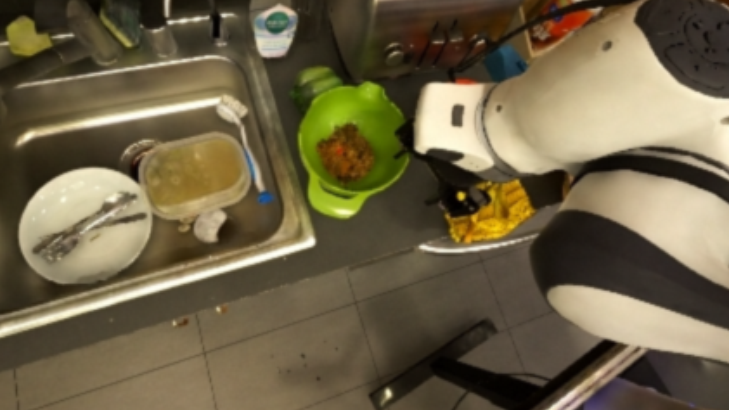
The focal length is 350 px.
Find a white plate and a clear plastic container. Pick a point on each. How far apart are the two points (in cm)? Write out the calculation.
White plate: at (54, 206), depth: about 66.5 cm
Clear plastic container: at (220, 180), depth: about 69.7 cm
Gap across the image: about 30.9 cm
Depth gap = 69.7 - 66.5 = 3.2 cm
Straight-line distance = sqrt(gap across the image^2 + depth gap^2) = sqrt(30.9^2 + 3.2^2) = 31.1 cm
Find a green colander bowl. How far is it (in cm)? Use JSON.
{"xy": [357, 106], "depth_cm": 63.6}
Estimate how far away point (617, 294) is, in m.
0.205
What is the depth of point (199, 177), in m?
0.692
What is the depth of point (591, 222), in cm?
22.3
